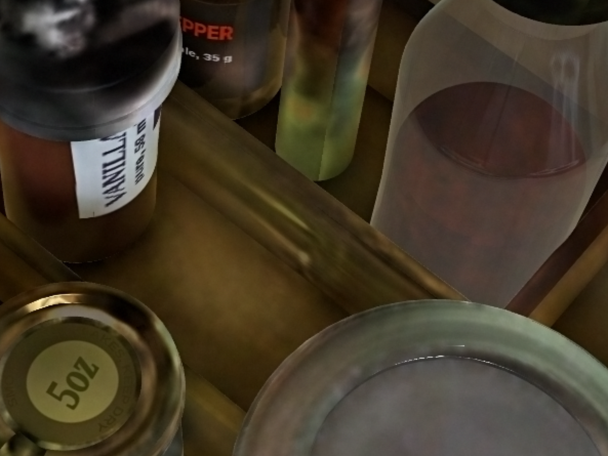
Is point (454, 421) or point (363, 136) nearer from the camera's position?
point (454, 421)

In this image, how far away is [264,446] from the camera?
0.226m

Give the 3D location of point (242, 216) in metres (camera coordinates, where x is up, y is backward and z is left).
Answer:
(0.003, -0.455, 0.017)

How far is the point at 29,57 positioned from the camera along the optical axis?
376 millimetres

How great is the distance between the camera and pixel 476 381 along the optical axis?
0.768 feet

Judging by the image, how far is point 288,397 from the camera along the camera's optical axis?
0.230m

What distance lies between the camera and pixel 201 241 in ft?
1.506

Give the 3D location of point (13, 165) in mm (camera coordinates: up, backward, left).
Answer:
(16, -418, 74)

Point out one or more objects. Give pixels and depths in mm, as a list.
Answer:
- black-topped container (57,24): 381 mm
- slim cylinder (332,18): 404 mm

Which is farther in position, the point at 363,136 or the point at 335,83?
the point at 363,136

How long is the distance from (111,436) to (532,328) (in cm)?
13.6

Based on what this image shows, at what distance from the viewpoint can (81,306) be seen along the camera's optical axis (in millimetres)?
363

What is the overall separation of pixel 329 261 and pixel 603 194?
0.078 metres

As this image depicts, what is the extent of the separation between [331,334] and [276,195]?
0.199 meters

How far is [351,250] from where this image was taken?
1.393 ft

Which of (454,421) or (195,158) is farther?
(195,158)

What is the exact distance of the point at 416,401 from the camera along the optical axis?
23.2 centimetres

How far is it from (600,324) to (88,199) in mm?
146
